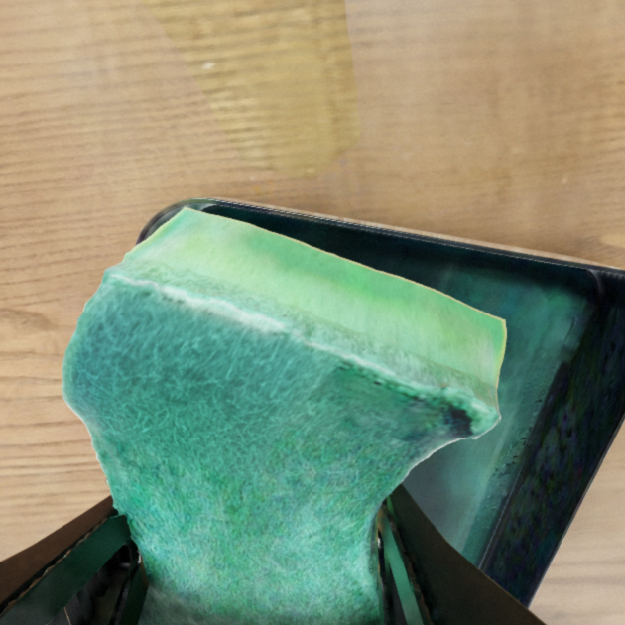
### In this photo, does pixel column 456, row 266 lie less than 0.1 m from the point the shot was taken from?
no

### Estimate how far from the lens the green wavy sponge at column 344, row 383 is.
0.078 m

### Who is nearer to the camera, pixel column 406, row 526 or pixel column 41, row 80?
pixel column 406, row 526

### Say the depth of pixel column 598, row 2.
0.169 m

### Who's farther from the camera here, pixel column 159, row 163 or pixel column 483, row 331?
pixel column 159, row 163

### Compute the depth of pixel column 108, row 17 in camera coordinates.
0.179 m

